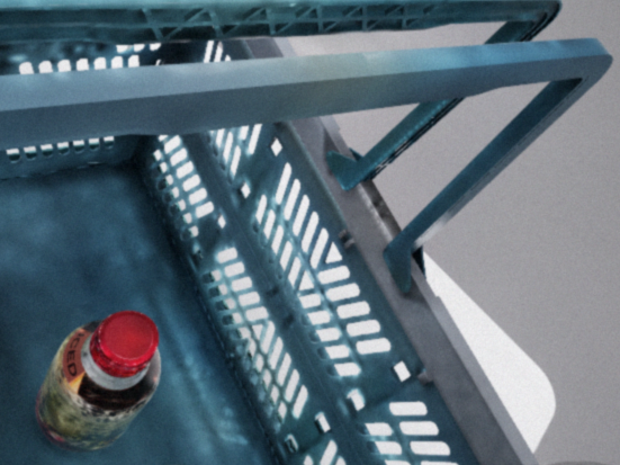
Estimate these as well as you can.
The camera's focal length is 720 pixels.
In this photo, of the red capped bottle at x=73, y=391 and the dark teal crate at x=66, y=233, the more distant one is the dark teal crate.
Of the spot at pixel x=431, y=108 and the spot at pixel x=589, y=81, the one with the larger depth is the spot at pixel x=431, y=108.
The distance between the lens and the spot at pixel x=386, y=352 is 17.5 inches.
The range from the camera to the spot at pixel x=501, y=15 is 11.8 inches.
